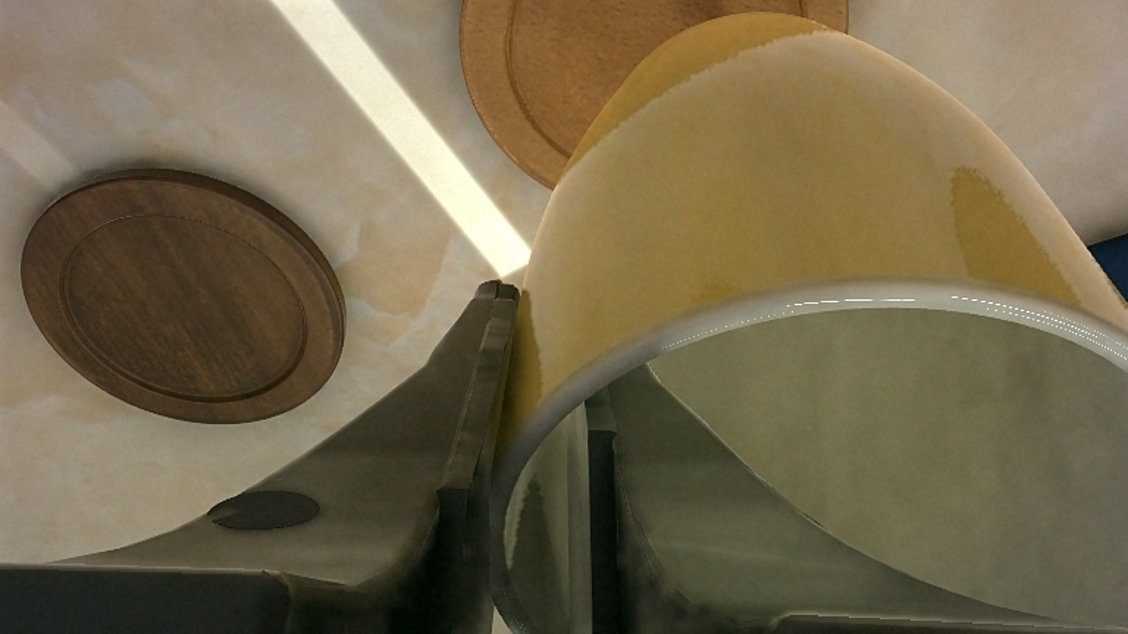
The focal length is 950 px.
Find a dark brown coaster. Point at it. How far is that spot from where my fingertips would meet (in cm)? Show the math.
Where the fingertips would meet: at (545, 258), depth ≈ 13.9 cm
Dark brown coaster: at (223, 278), depth ≈ 27.2 cm
Forward = object depth - fingertip depth = 27.2 - 13.9 = 13.3 cm
Right of the fingertips ≈ -9.4 cm
Down from the fingertips ≈ -0.3 cm
Straight-line distance = √(forward² + right² + down²) = √(13.3² + (-9.4)² + (-0.3)²) = 16.3 cm
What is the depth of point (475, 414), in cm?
9.4
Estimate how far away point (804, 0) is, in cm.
21.9
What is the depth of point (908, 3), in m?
0.23
